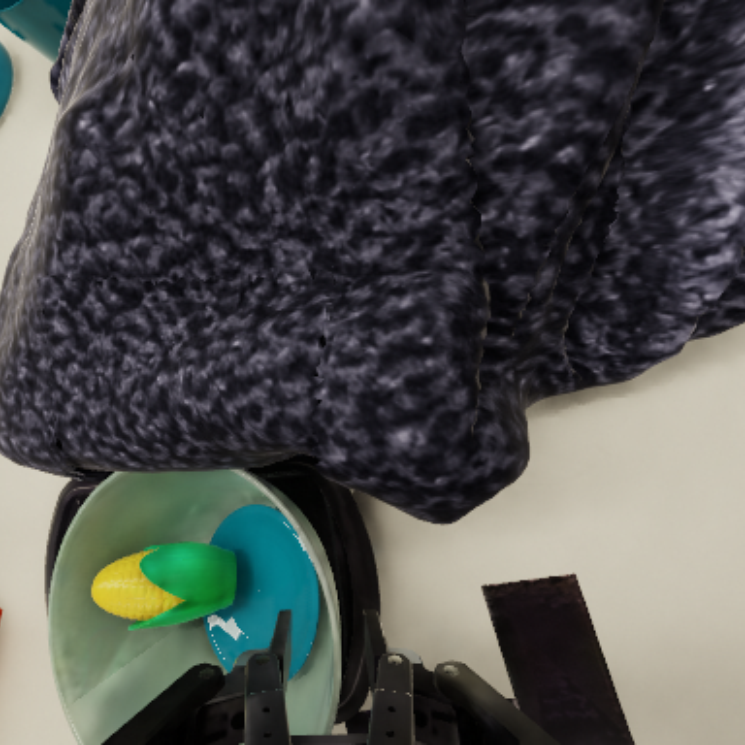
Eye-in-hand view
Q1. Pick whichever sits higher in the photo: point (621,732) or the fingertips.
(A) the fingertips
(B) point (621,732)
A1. A

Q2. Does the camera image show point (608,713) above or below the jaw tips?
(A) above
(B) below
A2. B

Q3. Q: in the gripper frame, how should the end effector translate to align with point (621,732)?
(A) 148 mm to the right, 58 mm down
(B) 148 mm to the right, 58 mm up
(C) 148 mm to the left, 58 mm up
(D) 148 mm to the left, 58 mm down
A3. A

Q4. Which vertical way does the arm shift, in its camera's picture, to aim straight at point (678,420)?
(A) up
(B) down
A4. A

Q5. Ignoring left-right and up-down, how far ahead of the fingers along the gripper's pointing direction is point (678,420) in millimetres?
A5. 9 mm

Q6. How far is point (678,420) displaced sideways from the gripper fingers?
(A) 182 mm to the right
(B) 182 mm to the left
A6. A

